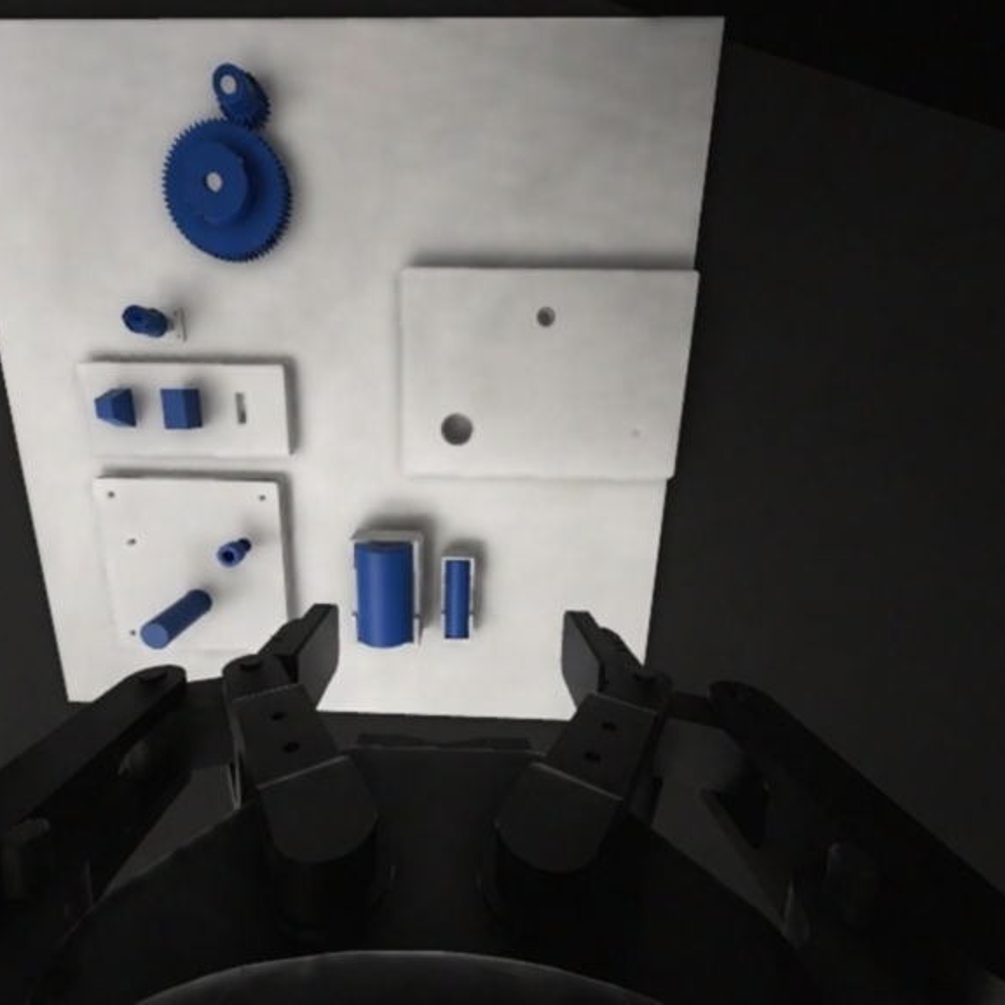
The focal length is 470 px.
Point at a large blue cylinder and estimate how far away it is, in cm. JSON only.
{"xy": [389, 609], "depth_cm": 26.2}
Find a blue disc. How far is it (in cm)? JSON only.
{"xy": [213, 217], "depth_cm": 22.9}
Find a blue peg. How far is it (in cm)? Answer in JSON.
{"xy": [159, 630], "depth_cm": 25.0}
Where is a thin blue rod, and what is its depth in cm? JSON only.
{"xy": [454, 587], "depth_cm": 27.6}
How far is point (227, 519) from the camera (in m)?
0.278
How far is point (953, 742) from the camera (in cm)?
31.3
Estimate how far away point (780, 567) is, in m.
0.289
